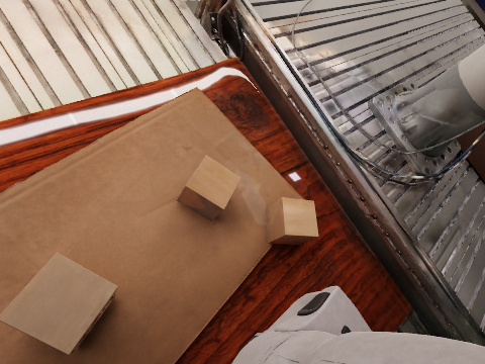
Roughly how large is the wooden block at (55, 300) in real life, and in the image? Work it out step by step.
Actual size ≈ 6.0 cm
Opposite edges: (29, 282), (90, 326)
Size in pixels = sqrt((90 - 29)^2 + (326 - 282)^2) = 75 px
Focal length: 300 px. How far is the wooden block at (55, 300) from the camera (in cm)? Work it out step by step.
Depth = focal length * actual size / size in pixels = 300 * 6.0 / 75 = 24.0 cm
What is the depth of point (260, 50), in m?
0.580
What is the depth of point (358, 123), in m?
0.620
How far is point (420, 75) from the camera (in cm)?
83.9
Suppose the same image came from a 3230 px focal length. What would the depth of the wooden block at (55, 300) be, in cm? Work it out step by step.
Depth = focal length * actual size / size in pixels = 3230 * 6.0 / 75 = 258.4 cm
